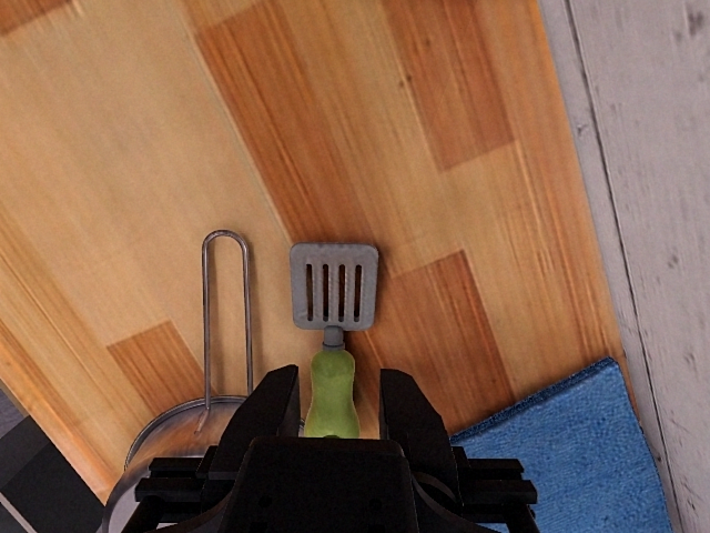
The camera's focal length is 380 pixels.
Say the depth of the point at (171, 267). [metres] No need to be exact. 0.15m.
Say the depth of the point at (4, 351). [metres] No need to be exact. 0.16m.
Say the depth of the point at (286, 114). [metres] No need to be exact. 0.13m.
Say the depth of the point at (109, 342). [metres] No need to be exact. 0.16m.
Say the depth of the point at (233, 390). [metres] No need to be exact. 0.16m.
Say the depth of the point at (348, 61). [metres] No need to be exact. 0.13m.
